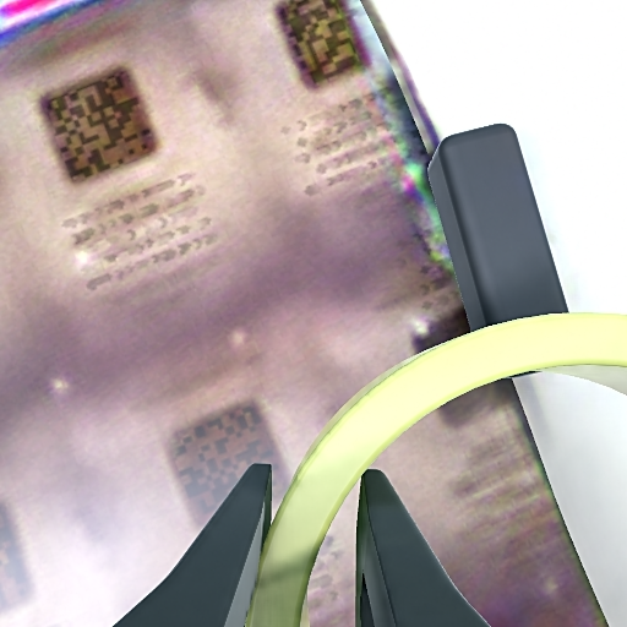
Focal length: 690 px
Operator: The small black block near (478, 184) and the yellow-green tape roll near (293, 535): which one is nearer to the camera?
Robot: the yellow-green tape roll
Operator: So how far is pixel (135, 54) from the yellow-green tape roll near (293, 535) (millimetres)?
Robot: 142 mm
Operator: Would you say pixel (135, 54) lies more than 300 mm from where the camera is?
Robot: no
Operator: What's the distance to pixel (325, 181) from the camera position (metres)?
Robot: 0.178 m
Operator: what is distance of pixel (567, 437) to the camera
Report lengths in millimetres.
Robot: 170 mm
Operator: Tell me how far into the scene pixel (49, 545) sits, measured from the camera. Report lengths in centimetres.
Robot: 16.9 cm
